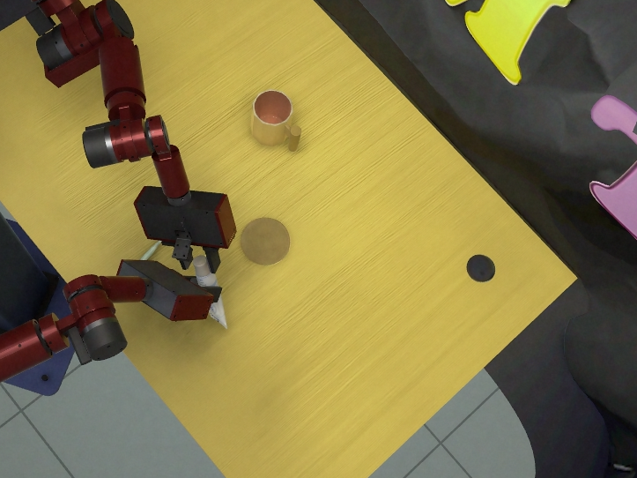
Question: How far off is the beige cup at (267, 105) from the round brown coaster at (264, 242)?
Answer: 0.28 m

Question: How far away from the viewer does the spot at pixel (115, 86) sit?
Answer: 1.28 m

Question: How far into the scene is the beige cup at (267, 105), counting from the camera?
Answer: 1.72 m

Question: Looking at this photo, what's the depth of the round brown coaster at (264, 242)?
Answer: 1.67 m

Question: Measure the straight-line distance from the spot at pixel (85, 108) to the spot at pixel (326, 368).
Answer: 0.72 m

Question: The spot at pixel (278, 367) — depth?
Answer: 1.59 m

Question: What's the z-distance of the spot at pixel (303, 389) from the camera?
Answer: 1.59 m

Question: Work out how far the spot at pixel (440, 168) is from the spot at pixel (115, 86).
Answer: 0.75 m

